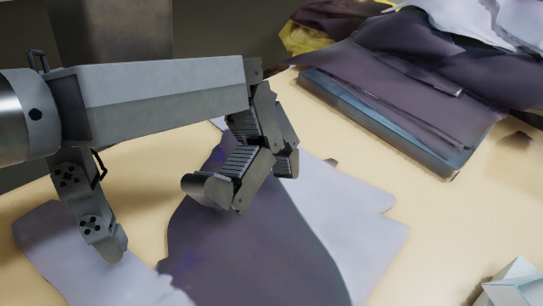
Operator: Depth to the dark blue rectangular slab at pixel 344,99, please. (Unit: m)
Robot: 0.558 m.
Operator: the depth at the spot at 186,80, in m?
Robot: 0.174 m.
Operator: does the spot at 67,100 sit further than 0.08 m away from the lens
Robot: Yes.
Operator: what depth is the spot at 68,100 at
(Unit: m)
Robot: 0.144 m.
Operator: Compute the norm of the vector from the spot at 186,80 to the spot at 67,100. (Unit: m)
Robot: 0.055 m.
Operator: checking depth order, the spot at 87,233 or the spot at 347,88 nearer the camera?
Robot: The spot at 87,233.
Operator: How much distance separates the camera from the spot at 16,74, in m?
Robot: 0.146 m.
